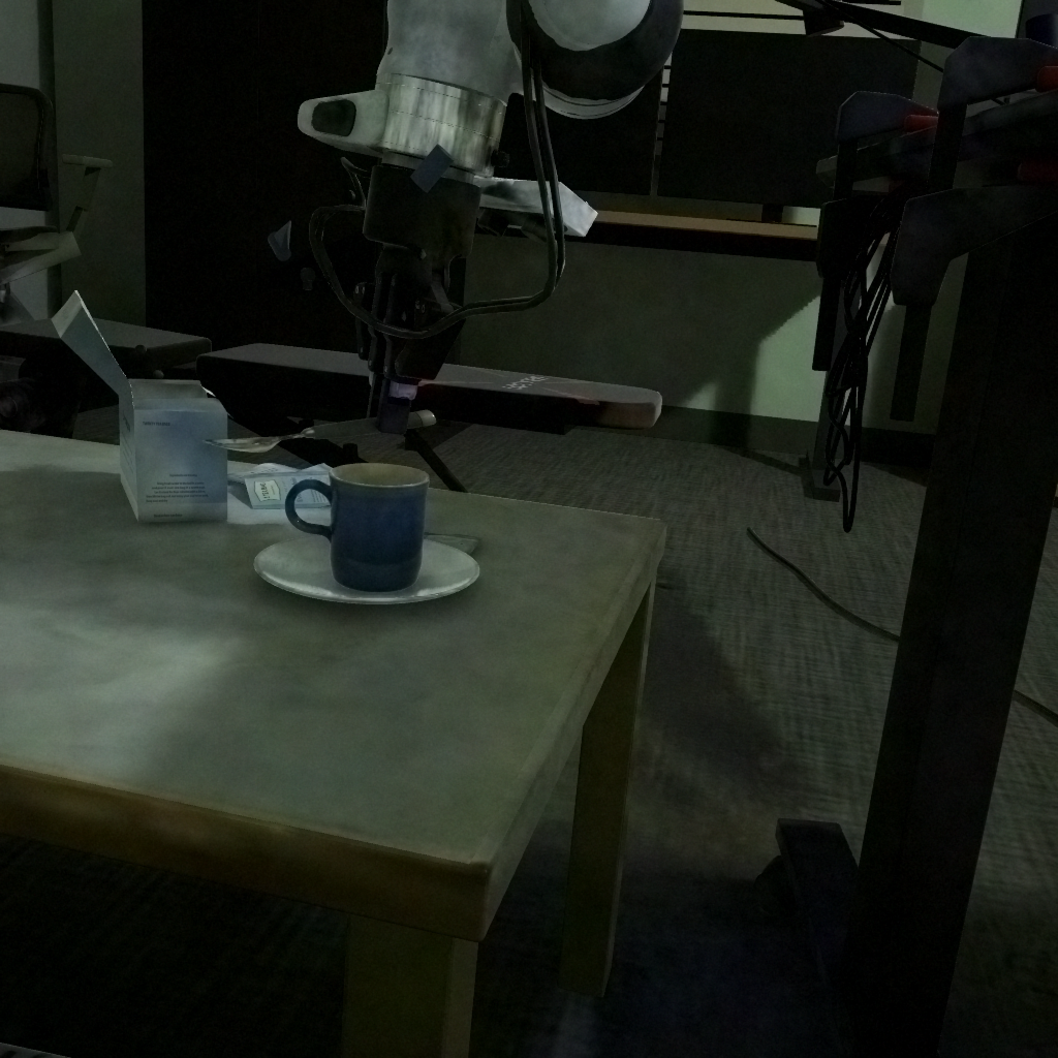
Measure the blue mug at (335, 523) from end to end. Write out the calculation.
True size ≈ 8.2 cm
Edges: (288, 519), (423, 532)
Size in pixels = √((423 - 288)² + (532 - 519)²) = 136 px
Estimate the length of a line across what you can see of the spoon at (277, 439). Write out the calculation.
True size ≈ 10.6 cm
Edges: (223, 447), (374, 427)
Size in pixels = √((374 - 223)² + (447 - 427)²) = 152 px
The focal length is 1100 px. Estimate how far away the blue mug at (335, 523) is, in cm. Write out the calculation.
Depth = focal length × true size / size in pixels = 1100 × 8.2 / 136 = 66.3 cm
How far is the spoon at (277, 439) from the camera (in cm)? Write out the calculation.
Depth = focal length × true size / size in pixels = 1100 × 10.6 / 152 = 76.7 cm
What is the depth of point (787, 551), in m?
2.530
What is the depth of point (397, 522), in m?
0.654
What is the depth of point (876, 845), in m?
0.851
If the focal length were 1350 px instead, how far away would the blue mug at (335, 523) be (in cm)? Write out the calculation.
Depth = focal length × true size / size in pixels = 1350 × 8.2 / 136 = 81.4 cm
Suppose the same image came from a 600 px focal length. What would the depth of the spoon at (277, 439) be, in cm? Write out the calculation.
Depth = focal length × true size / size in pixels = 600 × 10.6 / 152 = 41.8 cm
